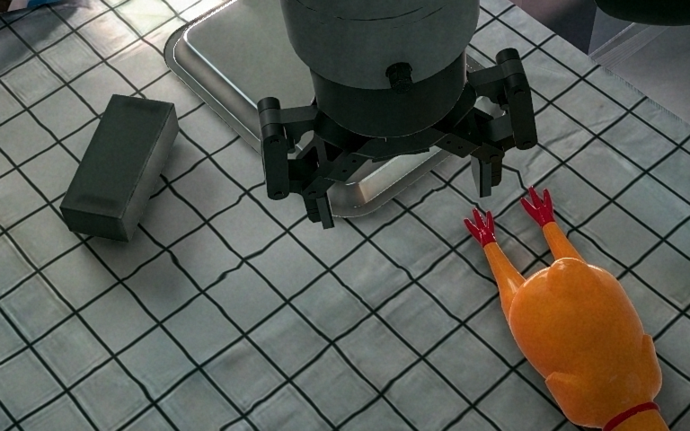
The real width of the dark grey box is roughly two inches.
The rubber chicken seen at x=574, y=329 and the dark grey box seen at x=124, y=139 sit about fourteen inches from each other.
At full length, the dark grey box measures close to five inches.
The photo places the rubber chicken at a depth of twenty-six inches.
